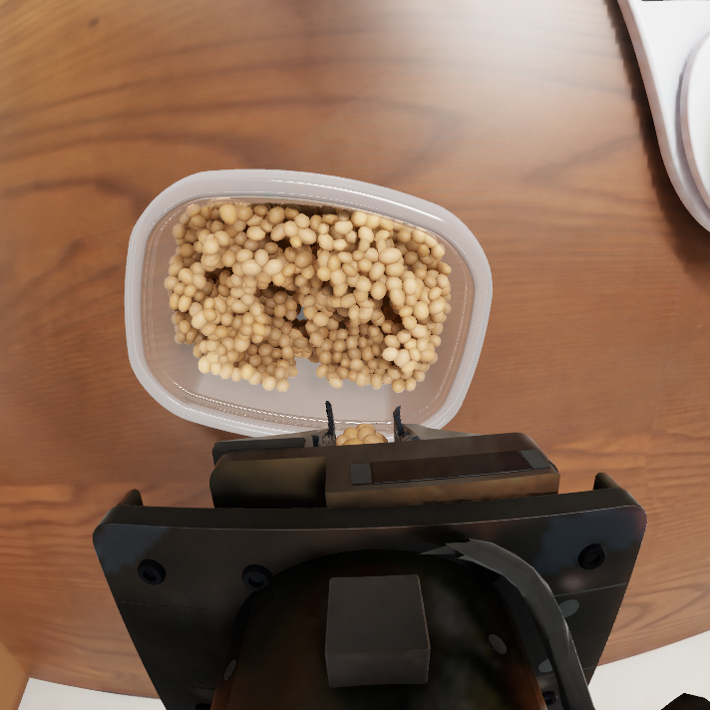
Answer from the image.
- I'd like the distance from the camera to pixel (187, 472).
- 32.7 centimeters.
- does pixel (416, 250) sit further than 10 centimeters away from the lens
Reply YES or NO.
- YES.
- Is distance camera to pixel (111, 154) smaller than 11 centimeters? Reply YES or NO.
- NO.
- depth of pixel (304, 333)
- 26.8 centimeters.
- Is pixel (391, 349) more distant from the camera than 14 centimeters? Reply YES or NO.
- YES.
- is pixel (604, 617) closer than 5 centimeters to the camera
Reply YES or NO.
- NO.
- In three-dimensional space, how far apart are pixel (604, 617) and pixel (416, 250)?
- 17.8 centimeters.
